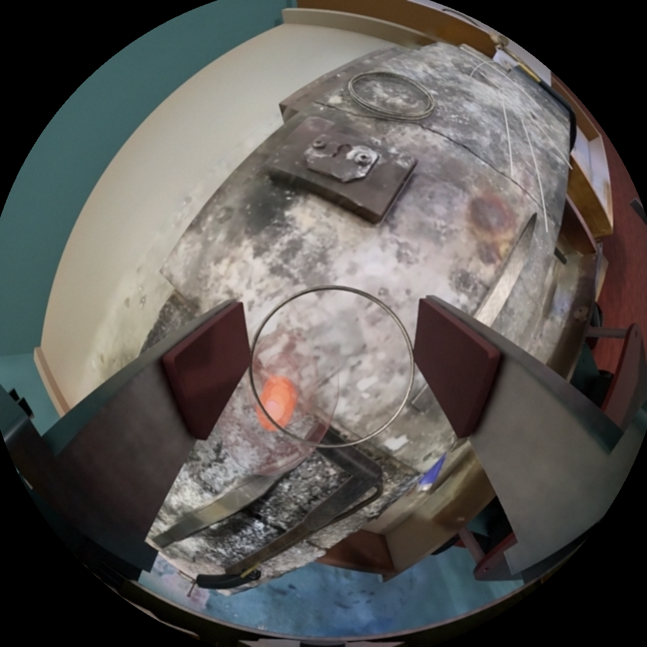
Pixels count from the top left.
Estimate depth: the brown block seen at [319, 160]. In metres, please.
0.097 metres

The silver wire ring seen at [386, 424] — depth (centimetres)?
8.2 centimetres

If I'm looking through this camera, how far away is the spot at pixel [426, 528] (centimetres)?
27.2 centimetres

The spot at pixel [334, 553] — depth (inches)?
9.6 inches

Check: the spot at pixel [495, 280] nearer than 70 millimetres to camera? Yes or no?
no

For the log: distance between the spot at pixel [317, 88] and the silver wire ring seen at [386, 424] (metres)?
0.230 metres

